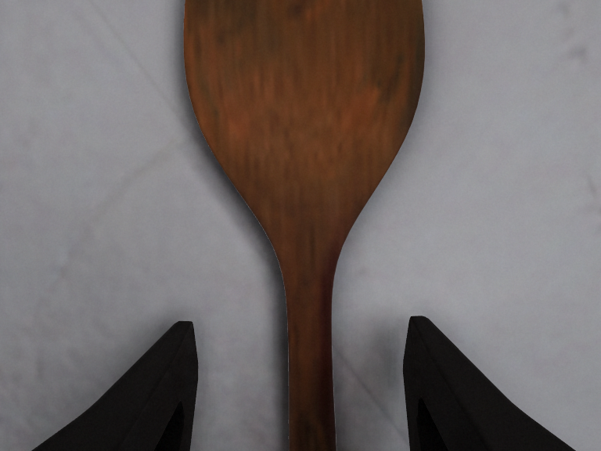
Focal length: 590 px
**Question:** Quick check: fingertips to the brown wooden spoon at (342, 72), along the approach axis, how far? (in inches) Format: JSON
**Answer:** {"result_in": 1.0}

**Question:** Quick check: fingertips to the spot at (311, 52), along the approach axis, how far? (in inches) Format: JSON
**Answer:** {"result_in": 1.1}

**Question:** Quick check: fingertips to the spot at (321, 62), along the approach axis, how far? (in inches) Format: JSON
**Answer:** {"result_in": 1.1}

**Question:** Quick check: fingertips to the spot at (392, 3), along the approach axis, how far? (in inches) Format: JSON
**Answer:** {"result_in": 1.0}

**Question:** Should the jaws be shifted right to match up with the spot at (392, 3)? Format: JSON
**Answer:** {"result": true}

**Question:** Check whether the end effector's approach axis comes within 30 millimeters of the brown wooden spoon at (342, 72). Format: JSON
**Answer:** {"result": false}

